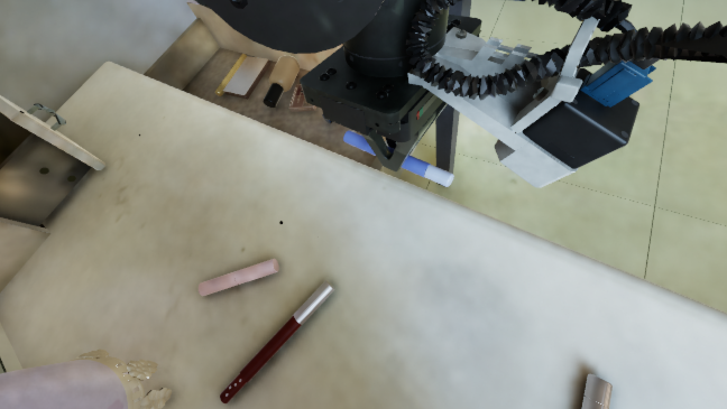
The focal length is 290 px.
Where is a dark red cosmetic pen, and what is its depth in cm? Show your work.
Position in the image: (241, 380)
Endpoints: (221, 401), (331, 283)
Apparent span = sqrt((331 - 221)**2 + (401 - 283)**2) = 161 px
Real span ~ 13.1 cm
Depth = focal length * real span / apparent span = 290 * 13.1 / 161 = 23.6 cm
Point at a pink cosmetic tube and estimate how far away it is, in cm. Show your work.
Position in the image: (233, 278)
Endpoints: (198, 290), (278, 264)
Apparent span = sqrt((278 - 198)**2 + (290 - 264)**2) = 84 px
Real span ~ 8.5 cm
Depth = focal length * real span / apparent span = 290 * 8.5 / 84 = 29.3 cm
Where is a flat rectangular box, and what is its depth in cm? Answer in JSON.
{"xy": [247, 76], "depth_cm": 63.8}
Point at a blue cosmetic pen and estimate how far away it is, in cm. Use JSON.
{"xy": [417, 167], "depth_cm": 22.6}
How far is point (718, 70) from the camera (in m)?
0.955
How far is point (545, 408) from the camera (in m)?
0.195
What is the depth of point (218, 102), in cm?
64.7
